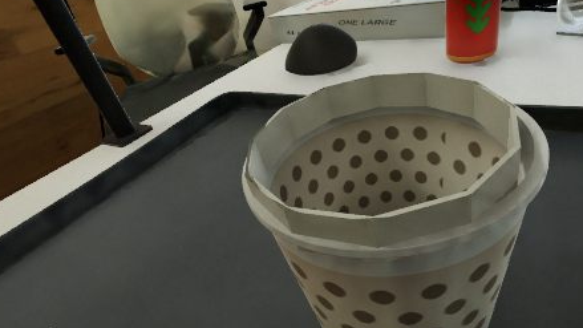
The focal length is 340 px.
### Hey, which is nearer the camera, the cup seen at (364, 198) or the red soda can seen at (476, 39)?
It looks like the cup is nearer.

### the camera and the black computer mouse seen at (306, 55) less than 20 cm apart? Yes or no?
No.

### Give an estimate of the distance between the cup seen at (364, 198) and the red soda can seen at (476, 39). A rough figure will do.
About 34 cm.

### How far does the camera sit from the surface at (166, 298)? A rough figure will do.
23 cm from the camera.

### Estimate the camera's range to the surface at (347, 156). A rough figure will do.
The depth is 15 cm.

